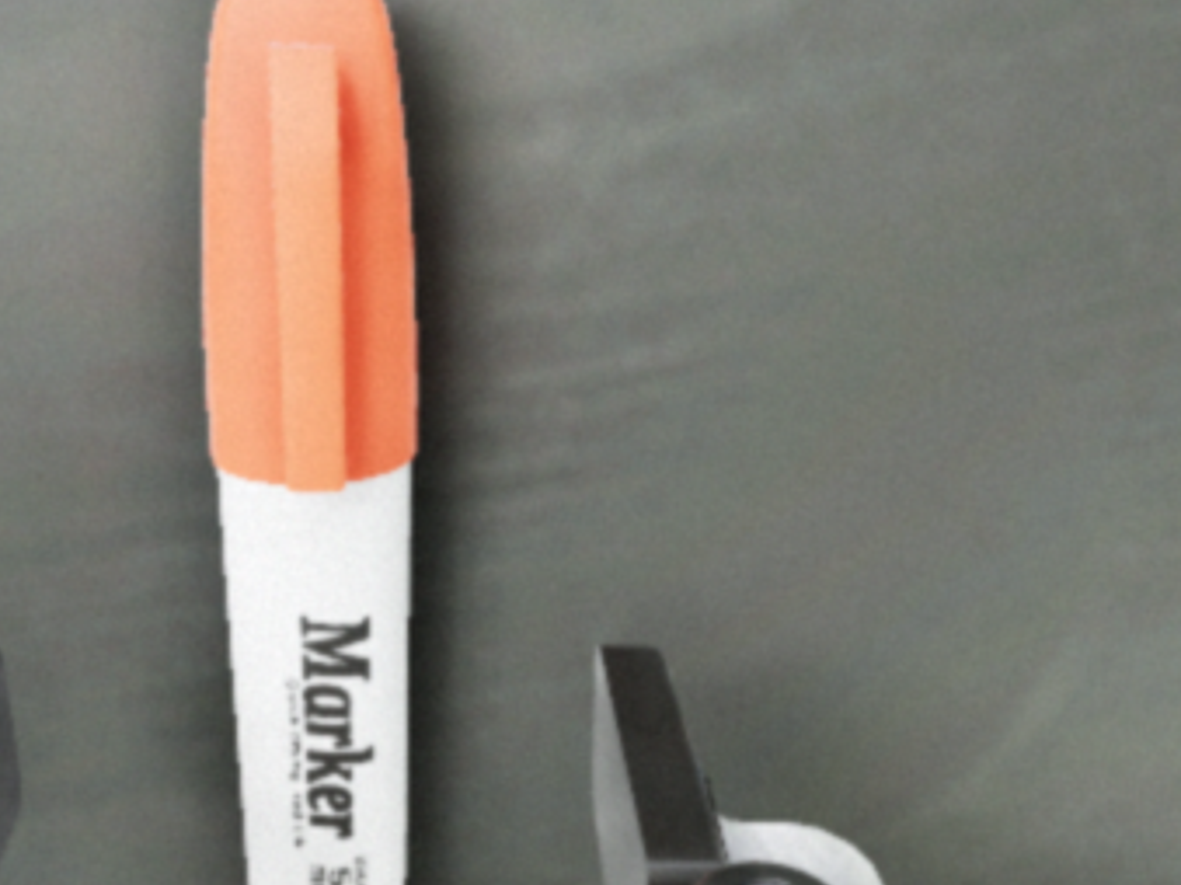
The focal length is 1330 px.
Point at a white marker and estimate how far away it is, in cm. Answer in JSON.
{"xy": [294, 688], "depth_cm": 15.4}
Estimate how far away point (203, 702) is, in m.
0.175
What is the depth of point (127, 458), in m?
0.160
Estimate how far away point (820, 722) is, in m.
0.176
